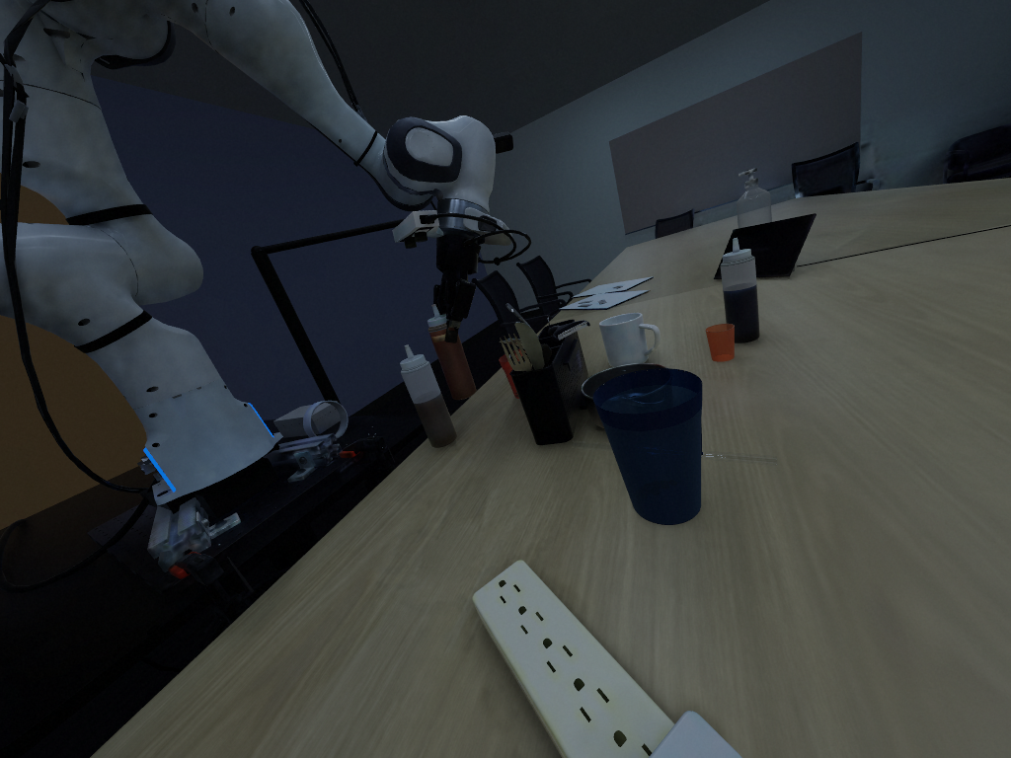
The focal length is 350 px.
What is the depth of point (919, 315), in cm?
51.1
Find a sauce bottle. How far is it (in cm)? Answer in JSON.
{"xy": [444, 431], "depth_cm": 56.4}
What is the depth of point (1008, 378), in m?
0.341
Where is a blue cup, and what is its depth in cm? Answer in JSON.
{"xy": [636, 420], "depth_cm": 25.7}
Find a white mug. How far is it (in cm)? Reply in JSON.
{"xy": [619, 351], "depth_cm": 63.7}
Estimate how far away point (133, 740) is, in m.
0.261
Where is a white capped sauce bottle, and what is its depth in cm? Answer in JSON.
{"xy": [740, 304], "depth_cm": 57.7}
